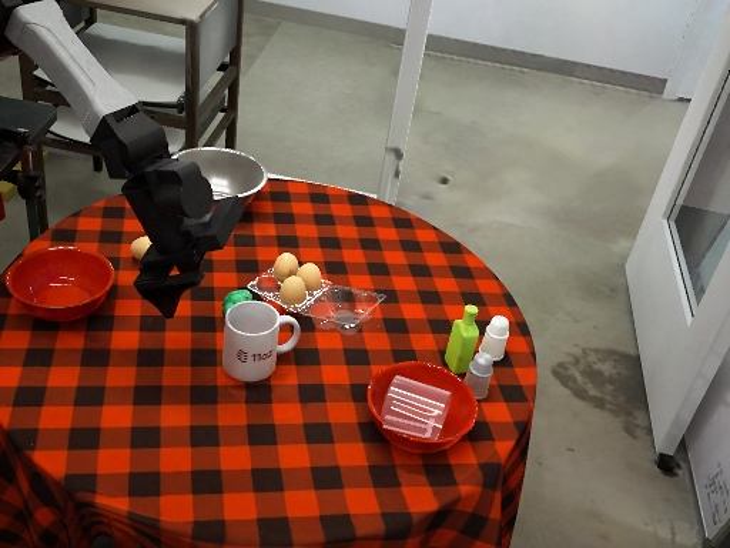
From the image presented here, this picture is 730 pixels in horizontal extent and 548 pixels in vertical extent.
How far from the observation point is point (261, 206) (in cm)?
169.2

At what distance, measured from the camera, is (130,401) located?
1.22m

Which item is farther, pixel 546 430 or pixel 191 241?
pixel 546 430

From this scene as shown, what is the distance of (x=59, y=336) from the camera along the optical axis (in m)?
1.31

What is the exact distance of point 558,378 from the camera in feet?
8.29

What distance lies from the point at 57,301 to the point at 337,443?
1.721 ft

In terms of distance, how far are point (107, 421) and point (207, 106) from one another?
1506 mm

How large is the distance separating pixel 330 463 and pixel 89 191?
209.8 centimetres

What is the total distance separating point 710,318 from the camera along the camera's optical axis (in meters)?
2.12

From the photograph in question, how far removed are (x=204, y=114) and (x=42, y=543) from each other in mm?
1528

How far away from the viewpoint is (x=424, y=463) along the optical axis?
1205 mm

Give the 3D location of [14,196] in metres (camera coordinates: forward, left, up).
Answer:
(2.894, 1.202, 0.267)

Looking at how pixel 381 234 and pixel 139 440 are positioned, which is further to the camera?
pixel 381 234

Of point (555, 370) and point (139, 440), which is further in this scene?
point (555, 370)

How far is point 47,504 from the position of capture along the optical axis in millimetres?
1165

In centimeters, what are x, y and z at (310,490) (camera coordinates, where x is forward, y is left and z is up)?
(113.7, 7.4, -29.2)

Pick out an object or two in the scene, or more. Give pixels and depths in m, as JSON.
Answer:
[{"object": "white mug", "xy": [261, 320], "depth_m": 1.309}, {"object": "clear egg carton", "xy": [328, 297], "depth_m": 1.447}, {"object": "green bottle", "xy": [465, 333], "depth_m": 1.320}, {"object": "red bowl", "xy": [64, 286], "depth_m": 1.404}, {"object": "clear plastic jug", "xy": [414, 408], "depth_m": 1.199}]

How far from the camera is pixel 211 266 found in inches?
59.41
